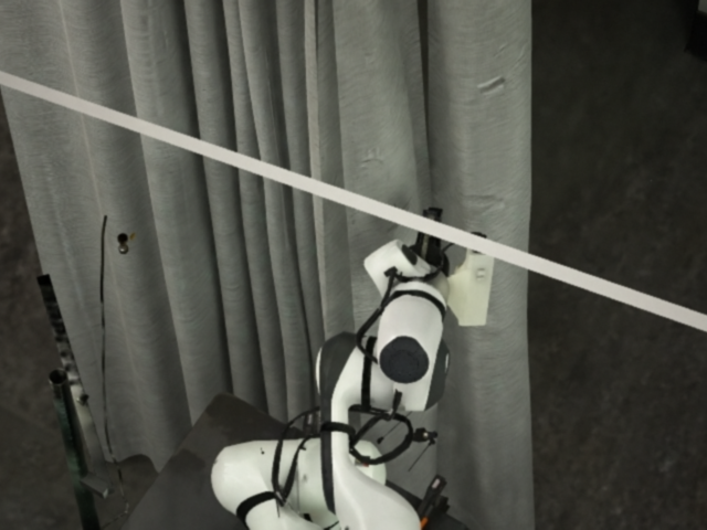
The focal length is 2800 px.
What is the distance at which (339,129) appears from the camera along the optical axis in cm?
402.9

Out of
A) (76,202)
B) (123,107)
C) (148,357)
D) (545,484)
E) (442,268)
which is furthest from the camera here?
(545,484)

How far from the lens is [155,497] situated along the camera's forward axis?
454.5 centimetres

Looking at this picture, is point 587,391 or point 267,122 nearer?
point 267,122

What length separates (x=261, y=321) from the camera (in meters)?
4.84

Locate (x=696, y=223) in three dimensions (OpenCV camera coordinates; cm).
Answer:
(70.0, -8.5, 571.3)

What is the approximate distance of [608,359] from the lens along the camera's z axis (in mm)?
5580

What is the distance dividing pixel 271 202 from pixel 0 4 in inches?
20.44

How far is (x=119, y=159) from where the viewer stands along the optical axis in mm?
4488

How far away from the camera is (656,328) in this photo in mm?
5608

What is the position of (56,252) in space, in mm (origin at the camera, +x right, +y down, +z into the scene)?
(-512, -22, 4836)

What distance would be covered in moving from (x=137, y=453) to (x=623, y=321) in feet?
3.30

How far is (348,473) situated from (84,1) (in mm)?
813

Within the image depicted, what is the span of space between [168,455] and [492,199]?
4.617ft

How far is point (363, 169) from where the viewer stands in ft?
13.14

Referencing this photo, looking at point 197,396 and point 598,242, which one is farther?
point 598,242

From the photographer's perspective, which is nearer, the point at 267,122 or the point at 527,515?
the point at 267,122

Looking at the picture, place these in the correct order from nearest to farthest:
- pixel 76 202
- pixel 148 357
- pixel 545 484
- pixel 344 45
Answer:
pixel 344 45 → pixel 76 202 → pixel 148 357 → pixel 545 484

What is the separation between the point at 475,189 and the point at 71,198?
87.5 centimetres

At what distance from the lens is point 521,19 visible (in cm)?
383.3

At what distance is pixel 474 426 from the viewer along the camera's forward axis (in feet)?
15.85

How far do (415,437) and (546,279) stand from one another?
1.58 m

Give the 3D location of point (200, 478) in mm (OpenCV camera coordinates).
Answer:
(-249, 348, 4559)
